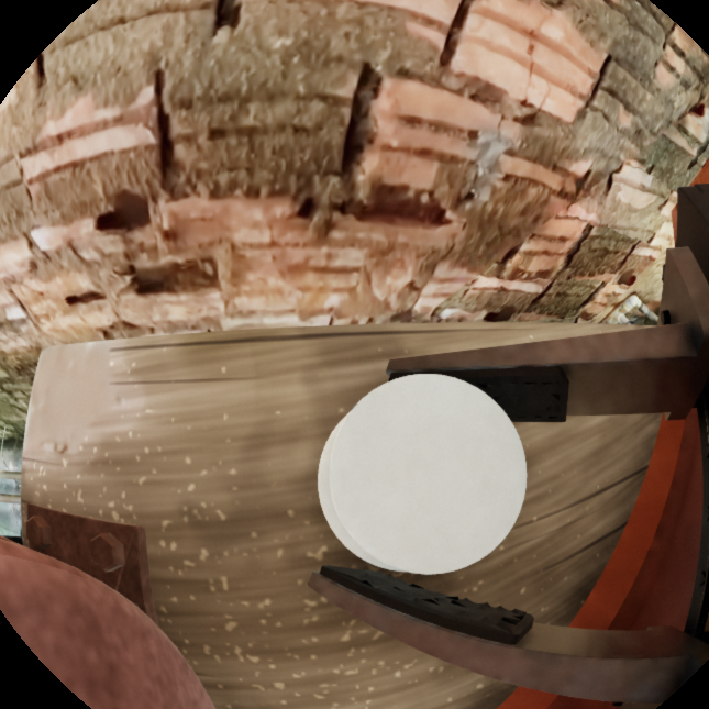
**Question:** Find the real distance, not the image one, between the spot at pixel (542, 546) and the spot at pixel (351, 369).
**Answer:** ~103 mm

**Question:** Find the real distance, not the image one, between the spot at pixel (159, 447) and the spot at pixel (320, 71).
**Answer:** ~313 mm

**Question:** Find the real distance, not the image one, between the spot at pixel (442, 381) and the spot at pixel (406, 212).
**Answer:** ~383 mm

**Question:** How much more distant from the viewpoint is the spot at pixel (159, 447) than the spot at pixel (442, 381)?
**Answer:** ~37 mm

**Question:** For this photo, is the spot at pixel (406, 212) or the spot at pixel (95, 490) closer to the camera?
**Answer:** the spot at pixel (95, 490)

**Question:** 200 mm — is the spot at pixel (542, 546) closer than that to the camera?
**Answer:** yes

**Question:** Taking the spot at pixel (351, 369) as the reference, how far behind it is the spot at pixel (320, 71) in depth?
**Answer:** ~85 mm

